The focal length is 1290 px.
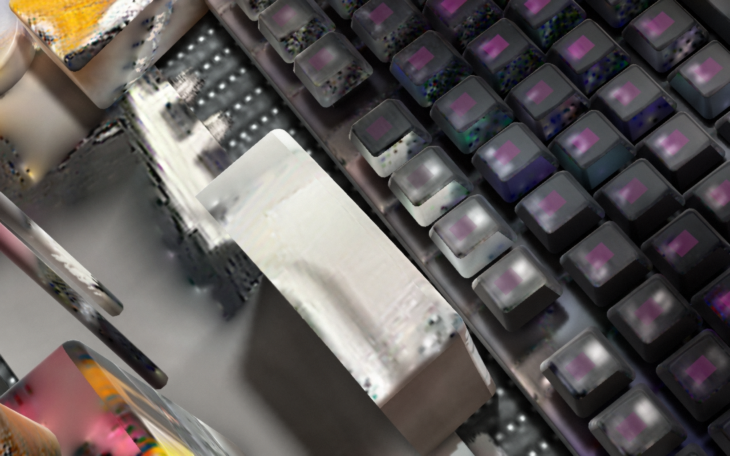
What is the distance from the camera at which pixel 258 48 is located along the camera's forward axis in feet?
1.28

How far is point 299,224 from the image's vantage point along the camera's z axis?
1.024 ft

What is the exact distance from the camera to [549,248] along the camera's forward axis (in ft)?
1.12

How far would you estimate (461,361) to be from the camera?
312mm

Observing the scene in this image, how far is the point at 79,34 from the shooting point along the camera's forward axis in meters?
0.39

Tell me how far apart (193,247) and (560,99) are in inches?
4.64

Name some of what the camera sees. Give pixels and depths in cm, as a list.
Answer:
- white carton (429,353): 29.5 cm

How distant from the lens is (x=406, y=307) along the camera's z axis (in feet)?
0.98

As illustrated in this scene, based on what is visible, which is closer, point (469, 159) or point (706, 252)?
point (706, 252)

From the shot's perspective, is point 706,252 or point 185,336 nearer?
point 706,252

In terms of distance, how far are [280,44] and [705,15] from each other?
0.12m

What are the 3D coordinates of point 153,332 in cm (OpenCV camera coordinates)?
(-6.2, 3.1, 37.8)

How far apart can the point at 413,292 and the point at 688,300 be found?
8.2 cm

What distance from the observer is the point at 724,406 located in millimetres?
318

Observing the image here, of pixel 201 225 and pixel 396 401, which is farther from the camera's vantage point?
pixel 201 225

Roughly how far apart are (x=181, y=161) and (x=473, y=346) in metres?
0.13

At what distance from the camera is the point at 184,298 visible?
0.38 m

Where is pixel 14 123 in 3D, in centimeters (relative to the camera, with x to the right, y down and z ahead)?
(-11.3, -3.4, 41.5)
